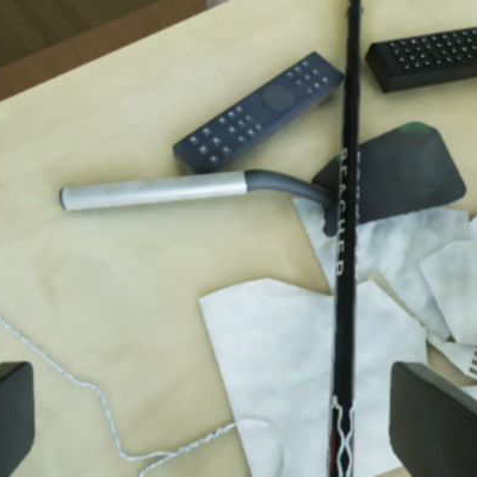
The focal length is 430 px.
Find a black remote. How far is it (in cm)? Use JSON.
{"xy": [215, 148], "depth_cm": 38.7}
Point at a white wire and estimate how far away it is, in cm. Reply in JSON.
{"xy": [214, 434], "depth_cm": 30.9}
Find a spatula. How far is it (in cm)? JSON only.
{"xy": [422, 175], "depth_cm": 37.4}
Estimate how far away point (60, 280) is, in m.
0.352
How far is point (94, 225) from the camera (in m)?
0.374
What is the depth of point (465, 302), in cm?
33.3
